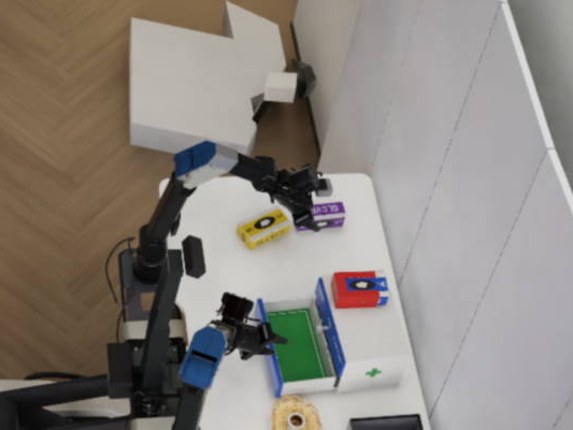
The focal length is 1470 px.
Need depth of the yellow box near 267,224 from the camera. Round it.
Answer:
3.9 metres.
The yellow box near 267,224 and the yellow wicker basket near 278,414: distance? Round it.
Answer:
0.6 metres.
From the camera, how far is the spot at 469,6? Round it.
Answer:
3.3 metres.
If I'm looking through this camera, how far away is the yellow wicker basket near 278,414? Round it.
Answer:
3.6 metres.
